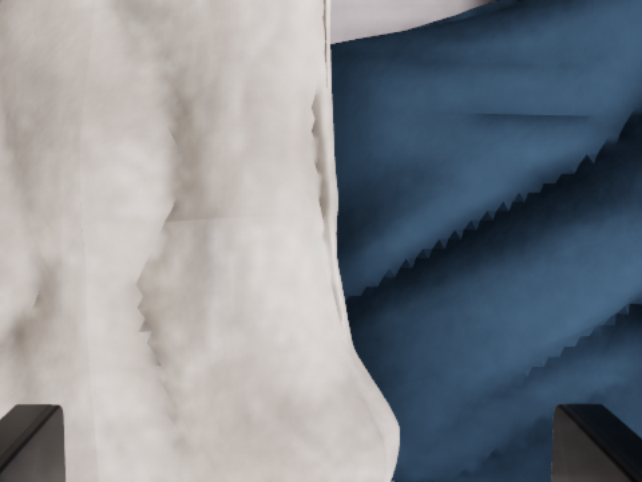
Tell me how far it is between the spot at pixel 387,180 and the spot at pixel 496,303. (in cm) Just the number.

3.9

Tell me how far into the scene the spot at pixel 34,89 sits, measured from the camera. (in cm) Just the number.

15.3

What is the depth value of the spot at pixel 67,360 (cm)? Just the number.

14.7

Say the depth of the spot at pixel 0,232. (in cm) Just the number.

15.2

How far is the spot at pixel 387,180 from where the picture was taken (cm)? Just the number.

18.7

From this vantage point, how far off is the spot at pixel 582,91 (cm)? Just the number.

18.9

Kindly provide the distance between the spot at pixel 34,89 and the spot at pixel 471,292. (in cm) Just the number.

10.5

